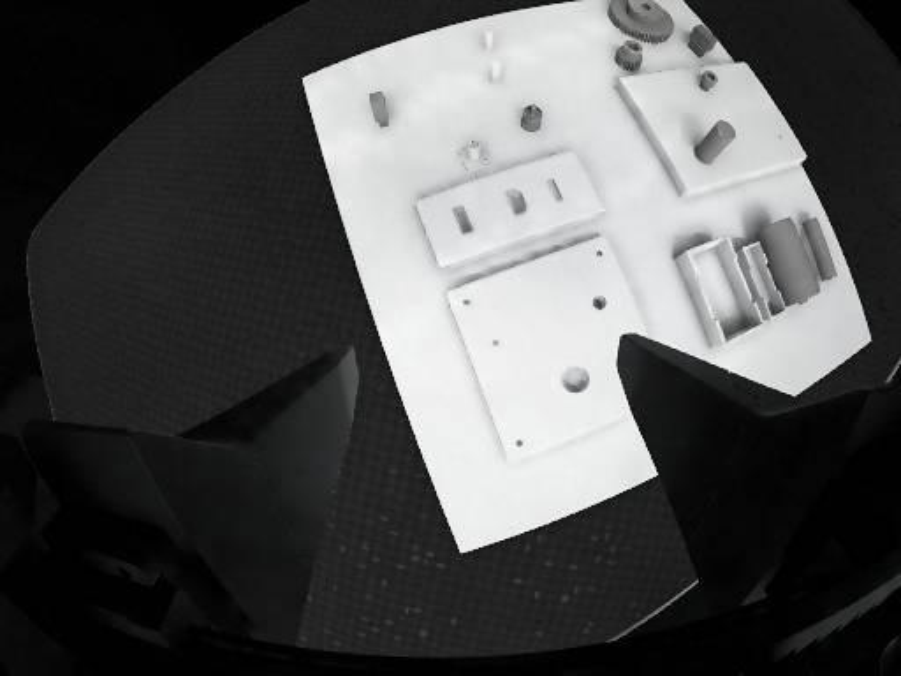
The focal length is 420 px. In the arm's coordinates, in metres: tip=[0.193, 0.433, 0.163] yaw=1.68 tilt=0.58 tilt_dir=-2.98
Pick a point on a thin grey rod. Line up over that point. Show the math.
Thin grey rod: at (826, 257)
Going straight down, the gripper lands at: (483, 375)
Gap right in the image: about 0.280 m
Gap up in the image: about 0.072 m
Image right, in the arm's axes = (cos(yaw), sin(yaw)) = (cos(1.68), sin(1.68)) = (-0.109, 0.994)
Image up, in the arm's axes = (-sin(yaw), cos(yaw)) = (-0.994, -0.109)
Move = gap right * image right + gap up * image up = 0.280 * (-0.109, 0.994) + 0.072 * (-0.994, -0.109) = (-0.102, 0.270) m
Target = tip + move = (0.193, 0.433) + (-0.102, 0.270) = (0.091, 0.703) m
Length of the move = sqrt((-0.102)^2 + 0.270^2) = 0.289 m
Lined up before moving (within 0.02 m)? 0.289 >= 0.02, so no
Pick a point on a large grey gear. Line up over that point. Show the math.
Large grey gear: at (632, 18)
Going straight down, the gripper lands at: (483, 375)
Gap right in the image: about 0.154 m
Gap up in the image: about 0.299 m
Image right, in the arm's axes = (cos(yaw), sin(yaw)) = (cos(1.68), sin(1.68)) = (-0.109, 0.994)
Image up, in the arm's axes = (-sin(yaw), cos(yaw)) = (-0.994, -0.109)
Move = gap right * image right + gap up * image up = 0.154 * (-0.109, 0.994) + 0.299 * (-0.994, -0.109) = (-0.314, 0.120) m
Target = tip + move = (0.193, 0.433) + (-0.314, 0.120) = (-0.121, 0.553) m
Length of the move = sqrt((-0.314)^2 + 0.120^2) = 0.336 m
Lined up before moving (within 0.02 m)? 0.336 >= 0.02, so no
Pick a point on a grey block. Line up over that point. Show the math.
Grey block: at (701, 34)
Going straight down, the gripper lands at: (483, 375)
Gap right in the image: about 0.209 m
Gap up in the image: about 0.276 m
Image right, in the arm's axes = (cos(yaw), sin(yaw)) = (cos(1.68), sin(1.68)) = (-0.109, 0.994)
Image up, in the arm's axes = (-sin(yaw), cos(yaw)) = (-0.994, -0.109)
Move = gap right * image right + gap up * image up = 0.209 * (-0.109, 0.994) + 0.276 * (-0.994, -0.109) = (-0.297, 0.178) m
Target = tip + move = (0.193, 0.433) + (-0.297, 0.178) = (-0.104, 0.611) m
Length of the move = sqrt((-0.297)^2 + 0.178^2) = 0.346 m
Lined up before moving (within 0.02 m)? 0.346 >= 0.02, so no
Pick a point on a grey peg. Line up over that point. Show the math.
Grey peg: at (703, 154)
Going straight down, the gripper lands at: (483, 375)
Gap right in the image: about 0.167 m
Gap up in the image: about 0.145 m
Image right, in the arm's axes = (cos(yaw), sin(yaw)) = (cos(1.68), sin(1.68)) = (-0.109, 0.994)
Image up, in the arm's axes = (-sin(yaw), cos(yaw)) = (-0.994, -0.109)
Move = gap right * image right + gap up * image up = 0.167 * (-0.109, 0.994) + 0.145 * (-0.994, -0.109) = (-0.162, 0.150) m
Target = tip + move = (0.193, 0.433) + (-0.162, 0.150) = (0.031, 0.583) m
Length of the move = sqrt((-0.162)^2 + 0.150^2) = 0.221 m
Lined up before moving (within 0.02 m)? 0.221 >= 0.02, so no
